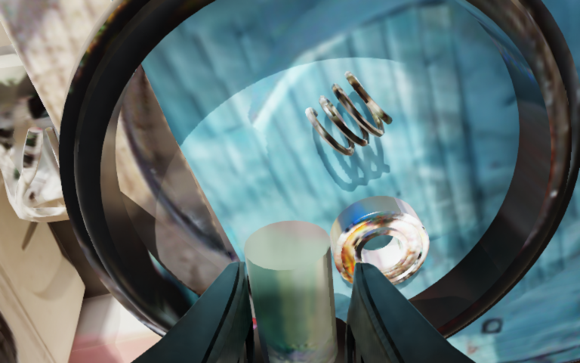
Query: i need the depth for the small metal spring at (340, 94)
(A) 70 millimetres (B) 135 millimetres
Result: B
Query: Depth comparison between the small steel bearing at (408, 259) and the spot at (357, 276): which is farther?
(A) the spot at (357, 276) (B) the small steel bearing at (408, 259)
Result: B
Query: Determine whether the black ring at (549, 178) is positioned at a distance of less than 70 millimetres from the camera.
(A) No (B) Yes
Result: A
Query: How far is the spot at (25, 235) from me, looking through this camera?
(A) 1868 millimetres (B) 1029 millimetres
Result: B
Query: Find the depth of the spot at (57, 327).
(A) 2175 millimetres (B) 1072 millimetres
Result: B
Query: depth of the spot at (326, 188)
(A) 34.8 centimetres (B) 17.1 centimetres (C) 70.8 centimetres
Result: B
